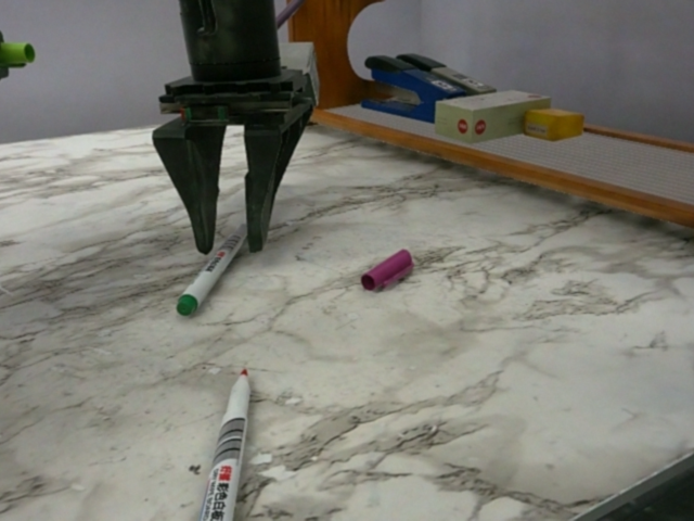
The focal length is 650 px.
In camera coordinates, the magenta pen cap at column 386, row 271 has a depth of 15.0 inches.
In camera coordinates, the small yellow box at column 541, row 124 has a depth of 24.5 inches.
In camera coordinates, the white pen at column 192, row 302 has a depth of 13.9 inches.
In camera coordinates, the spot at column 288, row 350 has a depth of 12.7 inches.
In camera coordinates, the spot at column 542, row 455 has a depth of 9.8 inches.
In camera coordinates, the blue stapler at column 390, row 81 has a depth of 29.0 inches.
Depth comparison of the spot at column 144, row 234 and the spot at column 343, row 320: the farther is the spot at column 144, row 234.
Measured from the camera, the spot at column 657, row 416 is 10.6 inches away.
